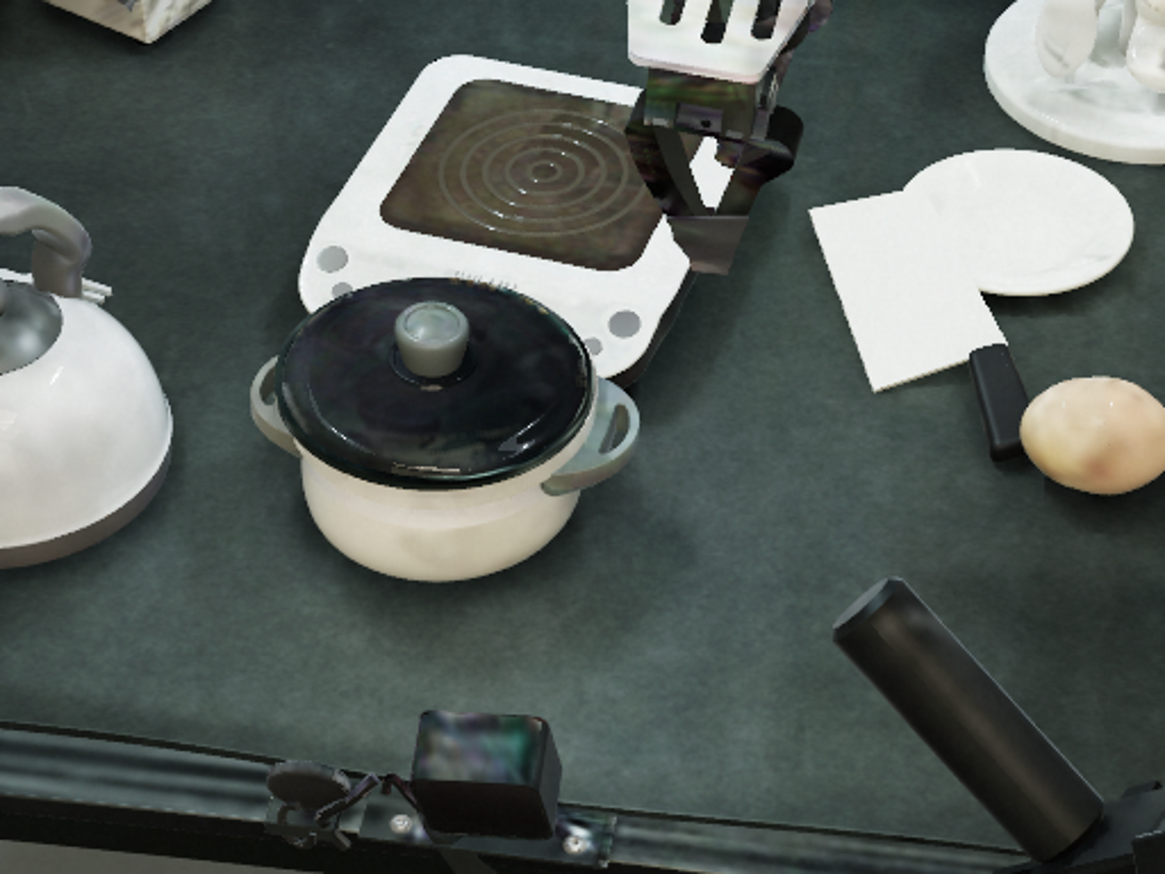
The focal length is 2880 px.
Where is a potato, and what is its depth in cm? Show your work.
Pixel: (1086, 433)
Edge pixels: (1092, 377), (1092, 493)
Span in the image = 493 - 377 = 116 px
True span ≈ 4.4 cm
Distance from the camera = focal length · true span / span in the image = 2880 · 4.4 / 116 = 109.2 cm
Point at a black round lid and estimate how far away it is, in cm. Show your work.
Pixel: (503, 399)
Edge pixels: (273, 384), (593, 384)
Span in the image = 593 - 273 = 320 px
True span ≈ 11.9 cm
Distance from the camera = focal length · true span / span in the image = 2880 · 11.9 / 320 = 107.1 cm
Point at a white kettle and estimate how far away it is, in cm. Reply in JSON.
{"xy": [73, 467], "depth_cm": 107.7}
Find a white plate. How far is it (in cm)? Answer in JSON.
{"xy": [1031, 224], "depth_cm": 123.9}
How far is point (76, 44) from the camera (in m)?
1.351
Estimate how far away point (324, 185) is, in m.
1.269
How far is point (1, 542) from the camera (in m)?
1.080
